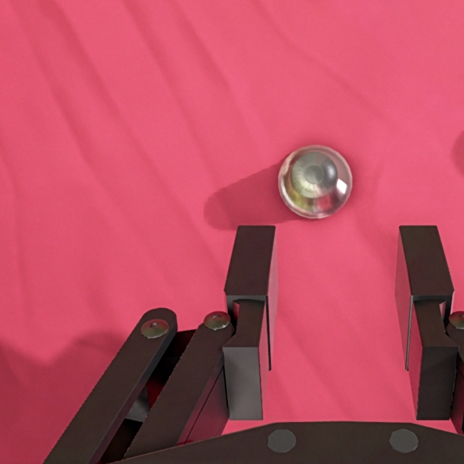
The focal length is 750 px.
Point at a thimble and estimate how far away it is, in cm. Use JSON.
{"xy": [301, 184], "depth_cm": 18.3}
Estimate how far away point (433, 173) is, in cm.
20.1
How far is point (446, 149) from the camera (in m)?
0.20
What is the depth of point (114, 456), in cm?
11.6
